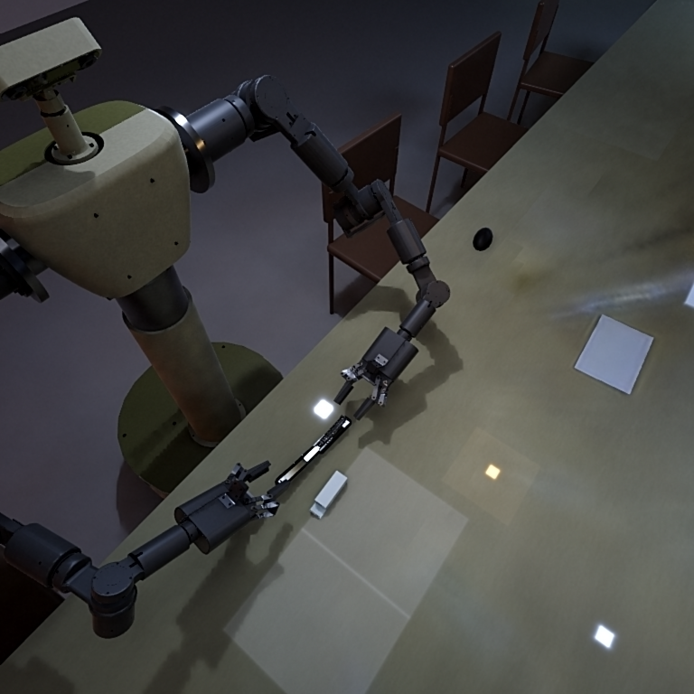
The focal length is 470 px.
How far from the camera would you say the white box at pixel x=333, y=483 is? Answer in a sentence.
It's 1019 mm away.
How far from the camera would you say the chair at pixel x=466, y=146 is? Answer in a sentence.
It's 2256 mm away.
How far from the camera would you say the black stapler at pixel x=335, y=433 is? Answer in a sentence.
It's 1097 mm away.
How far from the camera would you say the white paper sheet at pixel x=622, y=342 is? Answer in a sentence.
It's 1251 mm away.
